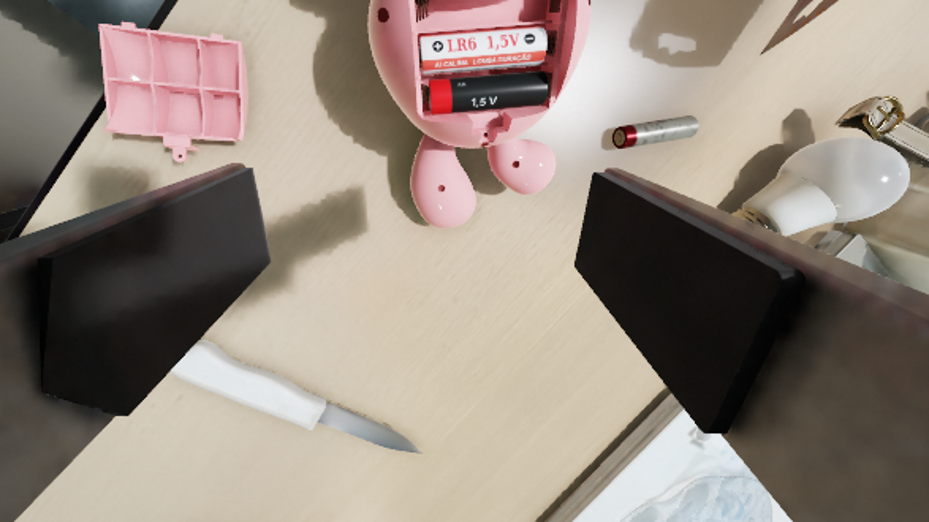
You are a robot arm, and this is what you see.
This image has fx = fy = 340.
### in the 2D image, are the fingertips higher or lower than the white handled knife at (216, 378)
Higher

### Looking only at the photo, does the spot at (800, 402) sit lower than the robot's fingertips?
Yep

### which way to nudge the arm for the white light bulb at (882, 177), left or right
Right

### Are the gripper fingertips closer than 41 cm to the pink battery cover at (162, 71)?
Yep

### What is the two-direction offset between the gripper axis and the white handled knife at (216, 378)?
Left: 13.3 cm, down: 13.6 cm

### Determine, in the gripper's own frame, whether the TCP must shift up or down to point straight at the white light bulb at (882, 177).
Down

